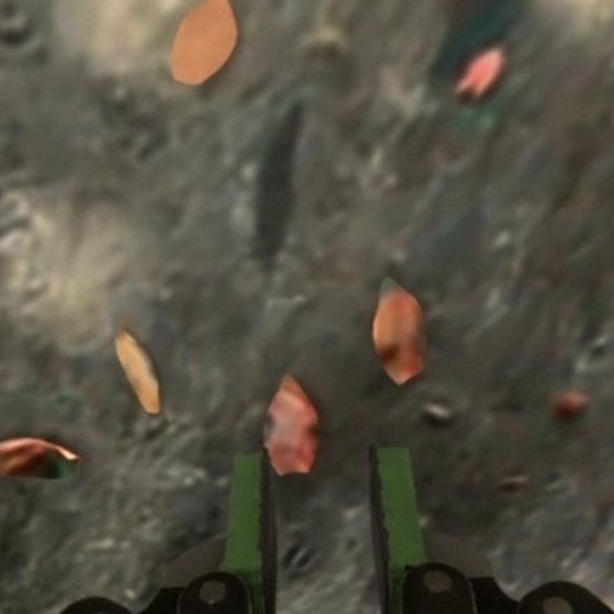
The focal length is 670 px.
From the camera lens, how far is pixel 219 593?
0.11 metres

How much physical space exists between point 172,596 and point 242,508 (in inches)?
0.89

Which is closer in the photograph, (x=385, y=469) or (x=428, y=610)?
(x=428, y=610)

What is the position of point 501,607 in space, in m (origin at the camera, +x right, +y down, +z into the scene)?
(0.033, 0.051, 0.113)

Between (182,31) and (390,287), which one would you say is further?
(390,287)

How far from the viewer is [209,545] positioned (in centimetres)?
13.0

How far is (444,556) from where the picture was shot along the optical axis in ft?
0.41

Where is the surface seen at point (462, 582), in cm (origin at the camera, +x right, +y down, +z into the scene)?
(2.6, 4.6, 11.1)

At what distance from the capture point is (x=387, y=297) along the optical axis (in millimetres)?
155

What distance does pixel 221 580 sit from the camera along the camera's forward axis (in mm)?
114

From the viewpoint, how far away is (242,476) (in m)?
0.15

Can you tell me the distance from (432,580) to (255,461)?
0.176 ft

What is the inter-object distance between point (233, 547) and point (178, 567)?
1.1 centimetres

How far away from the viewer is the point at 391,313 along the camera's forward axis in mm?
157

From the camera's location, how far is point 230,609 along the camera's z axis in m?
0.11

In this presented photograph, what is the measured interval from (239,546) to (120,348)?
0.06m

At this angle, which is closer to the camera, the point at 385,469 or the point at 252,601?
the point at 252,601
